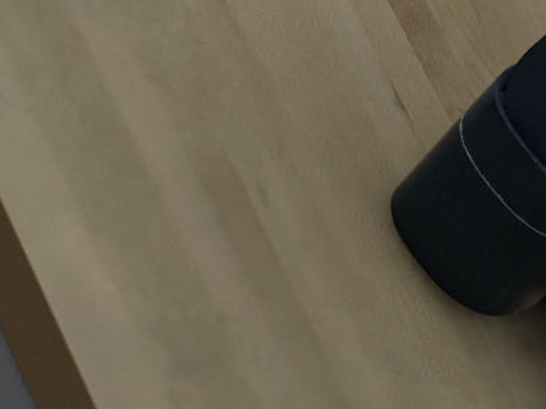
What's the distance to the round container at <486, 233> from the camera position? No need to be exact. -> 4.1 m
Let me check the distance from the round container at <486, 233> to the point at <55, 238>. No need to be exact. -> 0.4 m
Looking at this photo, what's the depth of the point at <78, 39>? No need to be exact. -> 4.1 m
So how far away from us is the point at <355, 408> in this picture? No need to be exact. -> 4.0 m
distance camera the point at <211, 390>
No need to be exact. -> 3.9 m
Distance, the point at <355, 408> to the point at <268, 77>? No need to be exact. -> 0.3 m
